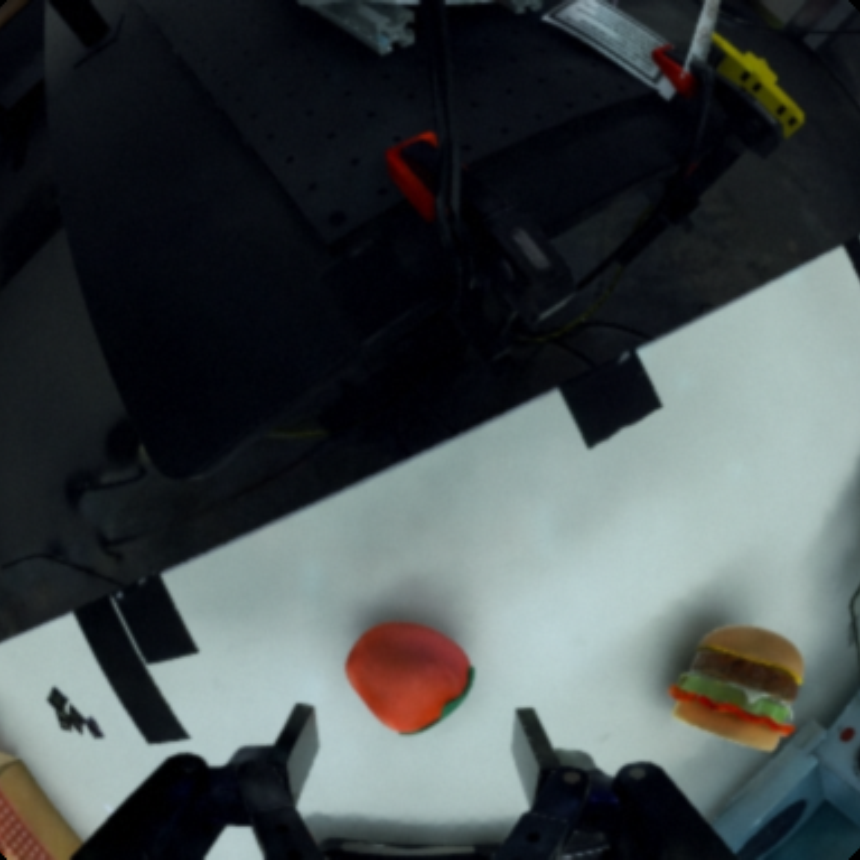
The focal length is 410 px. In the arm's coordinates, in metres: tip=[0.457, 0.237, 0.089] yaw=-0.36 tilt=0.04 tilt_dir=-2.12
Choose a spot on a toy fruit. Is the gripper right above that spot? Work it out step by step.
Toy fruit: pixel (410, 677)
Spot straight below the gripper: (416, 707)
Gap right in the image: about -0.002 m
Gap up in the image: about 0.012 m
Image right, in the arm's axes = (cos(yaw), sin(yaw)) = (cos(-0.36), sin(-0.36)) = (0.936, -0.352)
Image up, in the arm's axes = (-sin(yaw), cos(yaw)) = (0.352, 0.936)
Move = gap right * image right + gap up * image up = -0.002 * (0.936, -0.352) + 0.012 * (0.352, 0.936) = (0.002, 0.012) m
Target = tip + move = (0.457, 0.237) + (0.002, 0.012) = (0.459, 0.249) m
Distance to move = sqrt(0.002^2 + 0.012^2) = 0.012 m
Lined up (within 0.02 m)? 0.012 < 0.02, so yes
